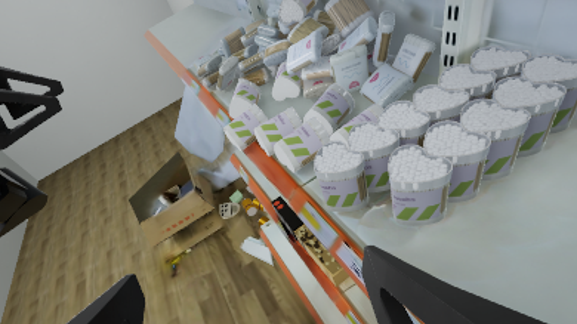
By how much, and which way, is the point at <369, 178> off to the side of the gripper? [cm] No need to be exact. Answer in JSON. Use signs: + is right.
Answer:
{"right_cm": 17}
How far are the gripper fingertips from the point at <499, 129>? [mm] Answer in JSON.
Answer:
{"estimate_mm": 330}
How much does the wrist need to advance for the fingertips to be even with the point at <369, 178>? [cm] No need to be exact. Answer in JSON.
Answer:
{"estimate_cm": 25}
